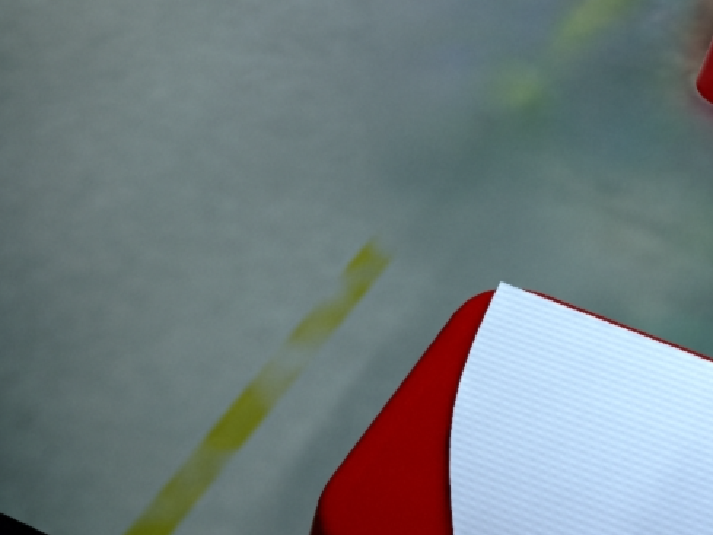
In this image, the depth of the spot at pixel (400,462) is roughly 1.2 metres.
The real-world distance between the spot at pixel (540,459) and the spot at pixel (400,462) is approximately 0.1 metres.
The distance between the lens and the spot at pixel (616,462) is 1.2 metres.
